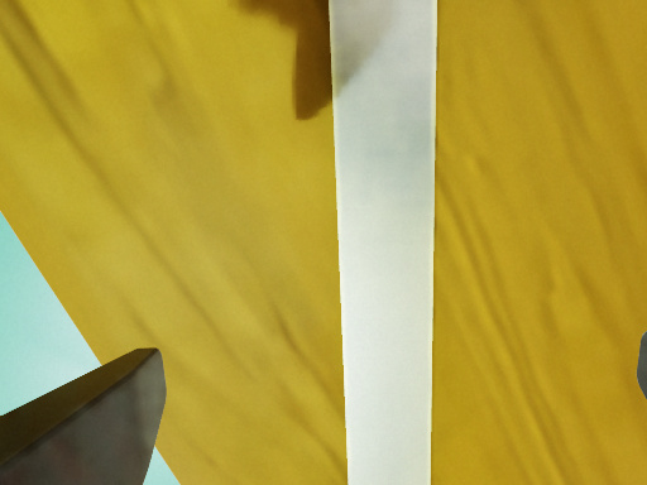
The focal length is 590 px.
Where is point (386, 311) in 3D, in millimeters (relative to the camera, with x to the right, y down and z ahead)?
(18, 20, 171)

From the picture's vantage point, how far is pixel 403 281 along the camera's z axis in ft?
0.552

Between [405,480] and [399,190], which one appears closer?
[399,190]

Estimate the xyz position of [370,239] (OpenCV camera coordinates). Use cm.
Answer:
(1.3, -0.1, 16.4)

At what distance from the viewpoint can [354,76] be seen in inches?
5.91

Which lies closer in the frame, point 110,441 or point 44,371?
point 110,441

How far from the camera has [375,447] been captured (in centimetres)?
18.6

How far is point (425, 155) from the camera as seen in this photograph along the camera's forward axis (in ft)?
0.514

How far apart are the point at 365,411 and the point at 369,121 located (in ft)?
0.288

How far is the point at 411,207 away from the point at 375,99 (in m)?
0.031

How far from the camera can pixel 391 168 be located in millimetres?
158

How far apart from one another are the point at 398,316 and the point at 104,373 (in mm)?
97

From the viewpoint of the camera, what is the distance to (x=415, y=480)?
19.0 centimetres

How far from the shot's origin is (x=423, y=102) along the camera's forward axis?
0.152 metres

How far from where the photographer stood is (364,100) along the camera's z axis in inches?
5.99

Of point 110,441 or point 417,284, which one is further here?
point 417,284
